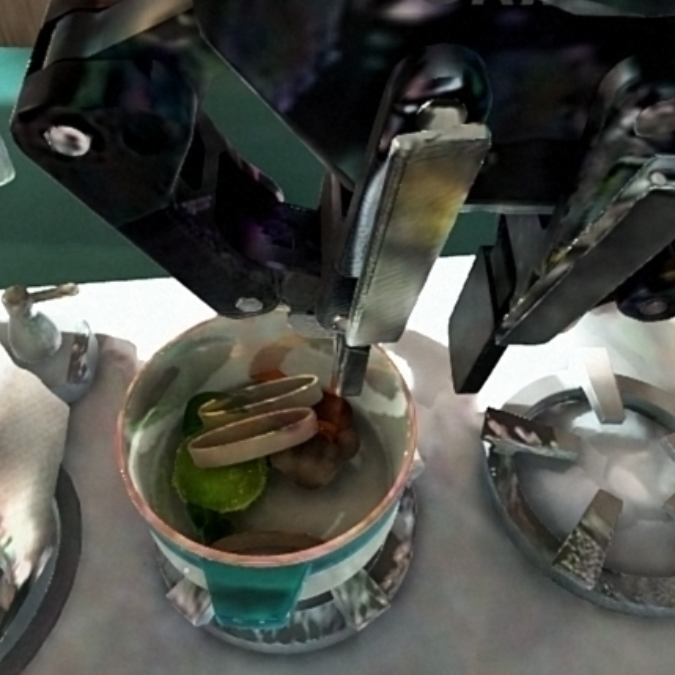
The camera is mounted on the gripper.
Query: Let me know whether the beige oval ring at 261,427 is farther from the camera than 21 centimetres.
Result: yes
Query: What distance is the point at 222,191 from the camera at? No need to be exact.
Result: Its depth is about 13 centimetres.
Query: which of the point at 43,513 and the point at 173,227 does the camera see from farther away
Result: The point at 43,513, by depth.
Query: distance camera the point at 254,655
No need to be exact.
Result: Depth: 30 centimetres.
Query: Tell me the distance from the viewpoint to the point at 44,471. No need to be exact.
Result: 33 centimetres, roughly.
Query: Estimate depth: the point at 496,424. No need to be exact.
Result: I'd estimate 35 centimetres.
